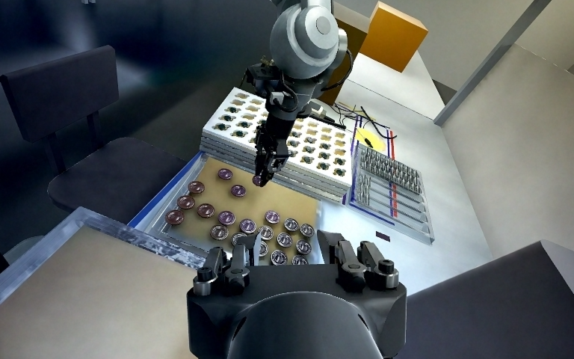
**Question:** How far left or right should I steer the arm to line up with the surface at 211,191, in cm?
**Answer:** left: 15.3

**Question:** How far does the TCP still need to travel forward to reach the level of the surface at 211,191, in cm?
**Answer:** 33.2

**Question:** Left or right of the claw is the surface at 244,217?
**Answer:** left

**Question:** I need the approach-axis distance from the fingertips to the surface at 244,217. In cm, please.
**Answer:** 30.8

**Question:** Gripper needs to face the surface at 51,316. What's the shift across and up/down, in cm?
**Answer:** left: 24.5 / down: 9.9

**Question:** Along the direction of approach, how far does the surface at 51,316 lie ahead of the tips, in cm?
**Answer:** 4.3

